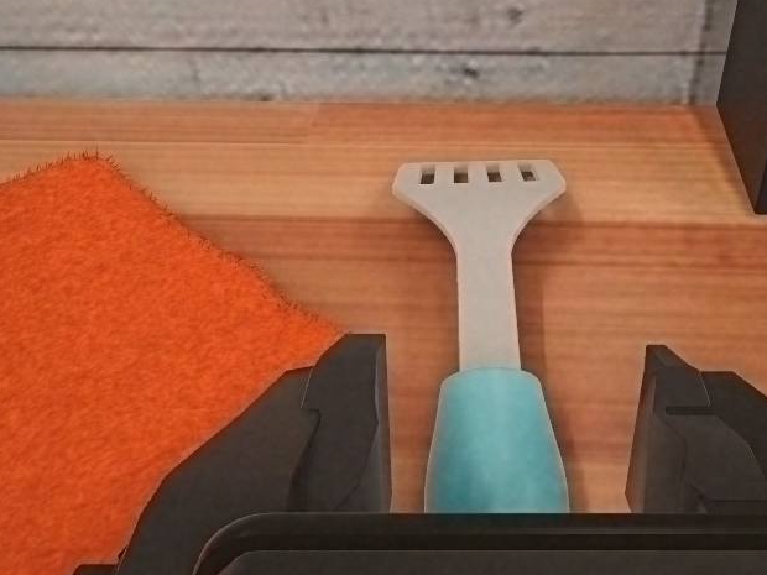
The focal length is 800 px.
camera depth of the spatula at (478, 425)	11cm
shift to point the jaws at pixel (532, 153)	right by 1cm, then up by 1cm
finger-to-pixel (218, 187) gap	10cm
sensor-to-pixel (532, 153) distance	19cm
